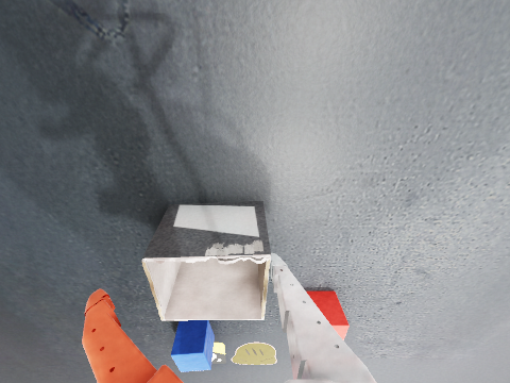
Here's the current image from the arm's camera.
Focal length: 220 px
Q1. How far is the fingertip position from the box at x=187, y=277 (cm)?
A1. 4.8 cm

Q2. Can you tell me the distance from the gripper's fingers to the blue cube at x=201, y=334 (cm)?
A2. 11.5 cm

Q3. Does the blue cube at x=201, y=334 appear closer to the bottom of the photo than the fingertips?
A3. yes

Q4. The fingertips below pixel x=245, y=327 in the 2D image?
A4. no

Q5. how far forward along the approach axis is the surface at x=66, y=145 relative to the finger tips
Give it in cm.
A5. 2.9 cm

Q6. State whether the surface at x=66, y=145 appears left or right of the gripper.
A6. left

